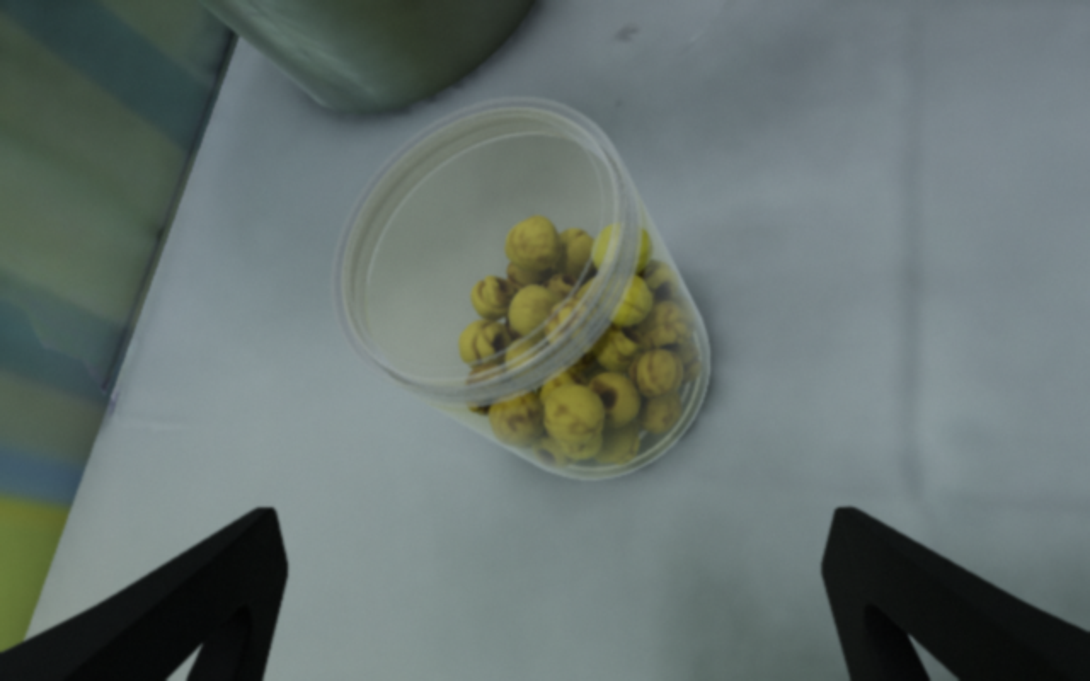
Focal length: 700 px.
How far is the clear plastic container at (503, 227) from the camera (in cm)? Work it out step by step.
Real span ≈ 9.5 cm
Opposite edges: (369, 372), (606, 136)
Apparent span = sqrt((606 - 369)^2 + (372 - 136)^2) = 334 px
Distance = focal length * real span / apparent span = 700 * 9.5 / 334 = 19.9 cm
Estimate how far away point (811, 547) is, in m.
0.250
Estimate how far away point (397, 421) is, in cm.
34.2
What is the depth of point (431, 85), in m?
0.410
